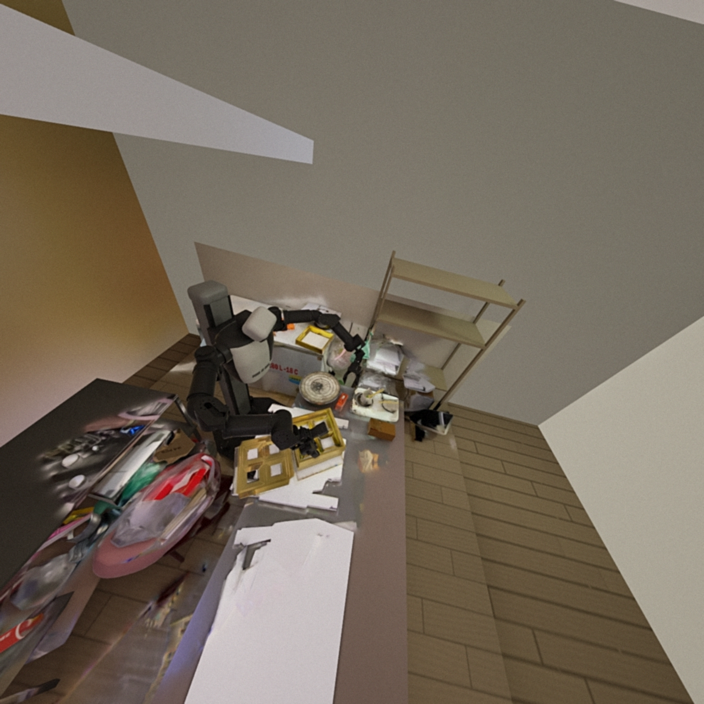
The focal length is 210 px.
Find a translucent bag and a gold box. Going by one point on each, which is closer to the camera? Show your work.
Translucent bag: pixel (131, 540), depth ≈ 93.0 cm
Gold box: pixel (315, 339), depth ≈ 199.8 cm
Depths: 93.0 < 199.8
Answer: translucent bag
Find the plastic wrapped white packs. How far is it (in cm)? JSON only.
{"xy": [386, 355], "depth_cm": 214.7}
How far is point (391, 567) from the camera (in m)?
0.95
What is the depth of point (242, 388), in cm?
153.6
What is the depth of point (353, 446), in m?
1.33
